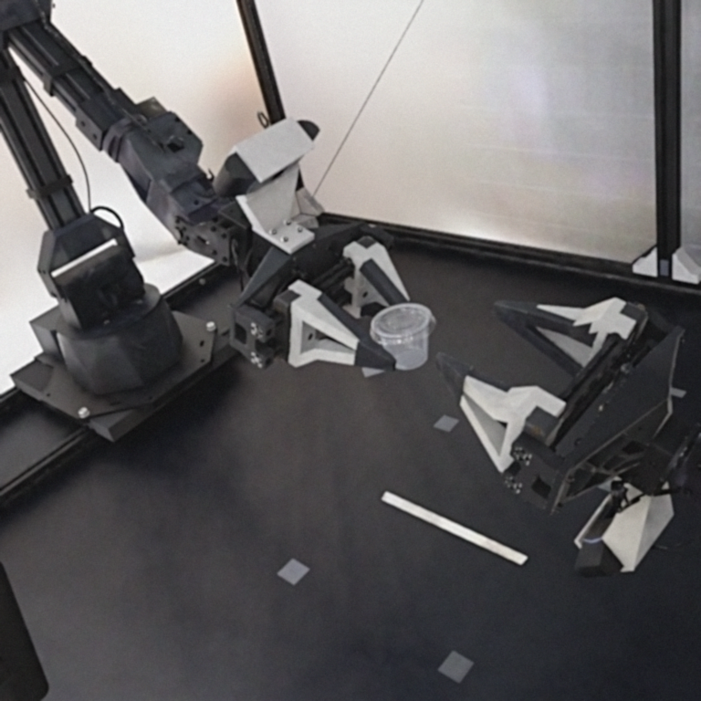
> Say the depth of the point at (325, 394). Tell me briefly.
0.897 m, roughly.
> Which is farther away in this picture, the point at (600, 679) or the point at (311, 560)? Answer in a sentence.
The more distant is the point at (311, 560).
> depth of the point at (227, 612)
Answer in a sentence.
I'd say 0.671 m.
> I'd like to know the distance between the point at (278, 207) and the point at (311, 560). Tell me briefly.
Roughly 0.298 m in a straight line.
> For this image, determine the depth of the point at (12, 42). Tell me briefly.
0.720 m from the camera.
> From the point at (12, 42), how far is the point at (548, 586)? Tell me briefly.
0.642 m or so.
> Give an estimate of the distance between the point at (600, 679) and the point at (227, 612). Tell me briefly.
About 0.294 m apart.
